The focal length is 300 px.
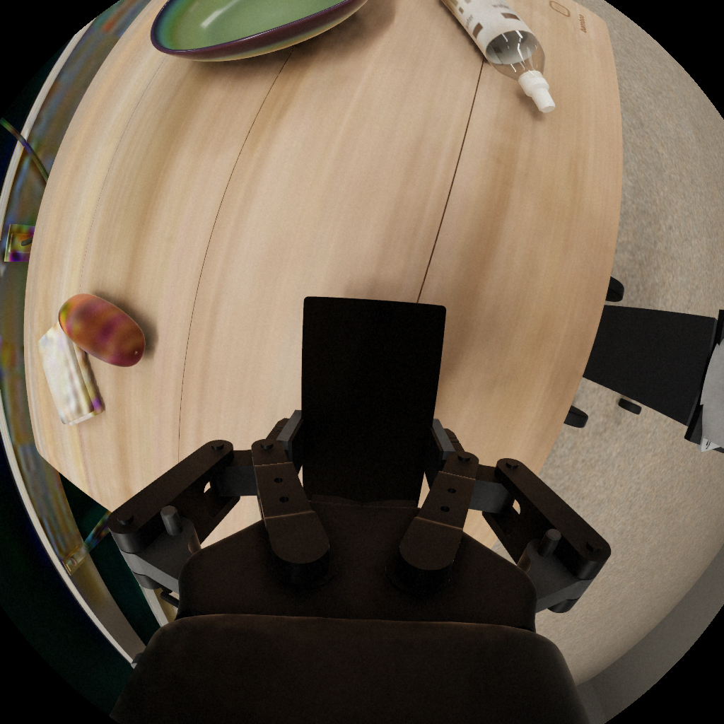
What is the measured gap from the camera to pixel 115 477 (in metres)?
0.236

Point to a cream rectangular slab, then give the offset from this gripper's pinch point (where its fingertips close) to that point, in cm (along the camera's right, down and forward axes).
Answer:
(72, 380), offset (-27.9, -1.9, 4.3)

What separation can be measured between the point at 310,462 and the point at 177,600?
1411 mm

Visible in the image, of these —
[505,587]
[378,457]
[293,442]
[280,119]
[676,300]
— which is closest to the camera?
[505,587]

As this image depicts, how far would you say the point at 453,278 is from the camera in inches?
7.34

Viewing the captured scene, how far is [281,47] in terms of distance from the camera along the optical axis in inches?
4.92

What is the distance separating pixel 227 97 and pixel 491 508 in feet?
1.050

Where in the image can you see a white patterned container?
(506, 61)

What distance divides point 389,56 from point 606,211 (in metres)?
0.216

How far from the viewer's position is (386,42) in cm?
14.4

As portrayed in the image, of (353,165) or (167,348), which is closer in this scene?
(353,165)

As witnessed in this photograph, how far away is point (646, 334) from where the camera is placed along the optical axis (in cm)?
30.4

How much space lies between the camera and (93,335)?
0.158 metres

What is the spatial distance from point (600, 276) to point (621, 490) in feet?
3.512

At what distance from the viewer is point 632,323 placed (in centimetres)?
33.8

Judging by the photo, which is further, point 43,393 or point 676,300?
point 676,300

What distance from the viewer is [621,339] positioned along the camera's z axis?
0.361m

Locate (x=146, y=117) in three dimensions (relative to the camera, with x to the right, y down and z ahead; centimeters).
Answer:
(-19.9, -22.7, 15.9)

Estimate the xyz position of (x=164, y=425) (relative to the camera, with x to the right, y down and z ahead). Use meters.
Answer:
(-0.171, 0.055, 0.217)
